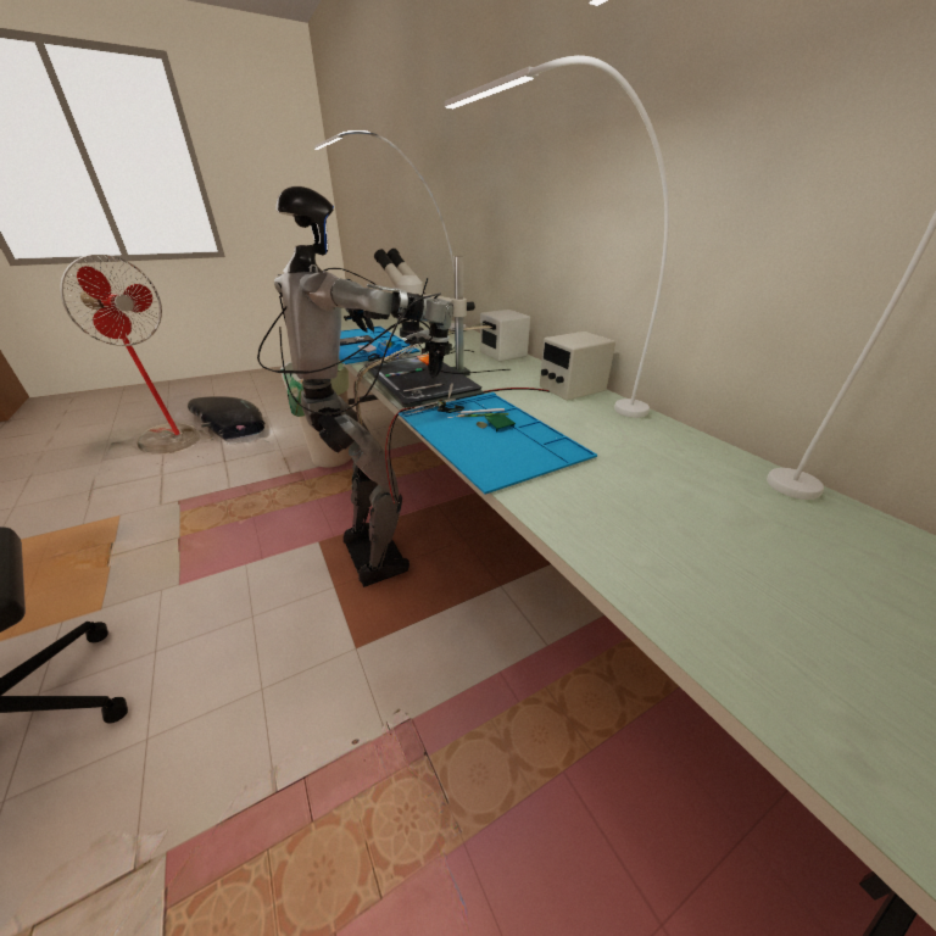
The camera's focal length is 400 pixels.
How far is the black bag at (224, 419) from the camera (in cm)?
245.9
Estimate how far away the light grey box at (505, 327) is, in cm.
151.4
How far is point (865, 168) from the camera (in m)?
0.659
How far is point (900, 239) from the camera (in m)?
0.647
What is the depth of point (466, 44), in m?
1.421
